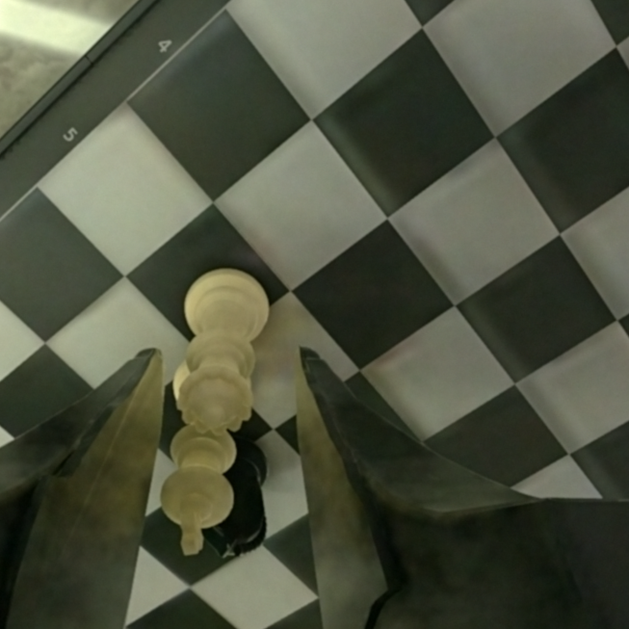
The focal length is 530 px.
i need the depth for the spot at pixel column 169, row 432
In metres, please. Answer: 0.180 metres
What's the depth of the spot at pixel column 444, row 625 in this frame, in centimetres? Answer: 5.1 centimetres
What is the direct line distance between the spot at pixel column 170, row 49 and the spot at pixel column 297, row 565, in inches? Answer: 7.2 inches
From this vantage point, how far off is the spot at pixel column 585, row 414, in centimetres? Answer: 19.2 centimetres
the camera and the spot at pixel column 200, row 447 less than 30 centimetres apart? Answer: yes
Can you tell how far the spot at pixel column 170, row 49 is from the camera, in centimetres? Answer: 13.0 centimetres
